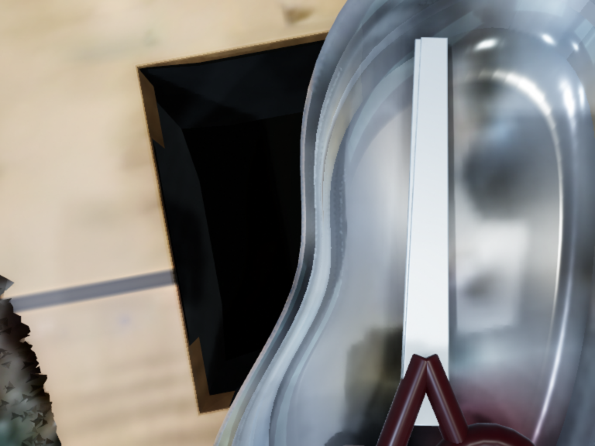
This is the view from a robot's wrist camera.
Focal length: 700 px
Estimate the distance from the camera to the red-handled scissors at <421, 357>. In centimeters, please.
19.7

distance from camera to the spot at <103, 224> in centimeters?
22.3

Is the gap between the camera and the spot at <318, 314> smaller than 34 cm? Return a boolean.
True

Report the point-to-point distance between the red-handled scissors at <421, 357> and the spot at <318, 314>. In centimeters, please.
3.6

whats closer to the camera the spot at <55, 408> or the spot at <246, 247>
spot at <55, 408>

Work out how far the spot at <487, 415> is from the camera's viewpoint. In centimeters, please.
22.0

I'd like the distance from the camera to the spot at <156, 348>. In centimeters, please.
22.2

